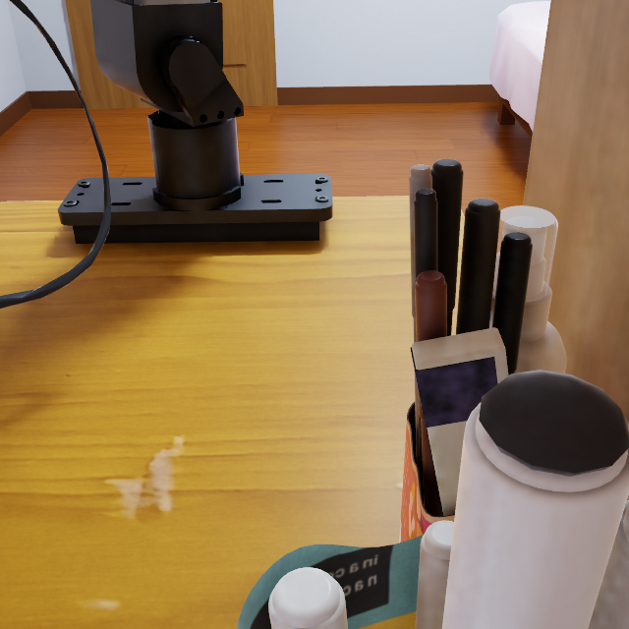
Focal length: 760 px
Input: I'd like the distance from the camera to the surface at (558, 268). Use cm. Format: JSON
Output: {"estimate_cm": 29.9}
Input: Compared with the pen @ (509, 327), is the surface at (325, 337) farther from the camera? Format: JSON
Output: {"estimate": true}
Input: Which of the surface at (162, 2) or the surface at (171, 577) is the shorter distance from the camera? Format: JSON
Output: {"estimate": "surface at (171, 577)"}
